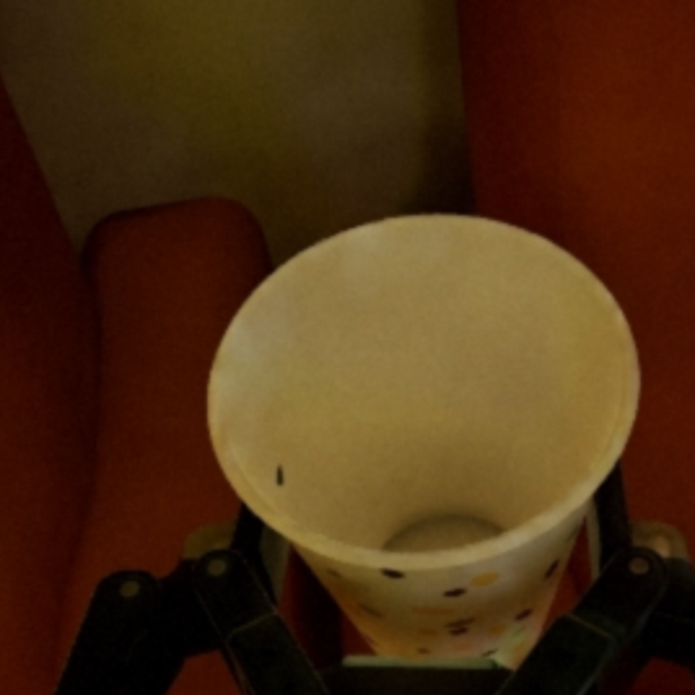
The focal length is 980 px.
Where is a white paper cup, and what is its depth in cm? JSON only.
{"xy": [424, 473], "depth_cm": 28.9}
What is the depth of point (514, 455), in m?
0.270
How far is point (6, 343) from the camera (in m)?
0.293
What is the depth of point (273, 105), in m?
0.436
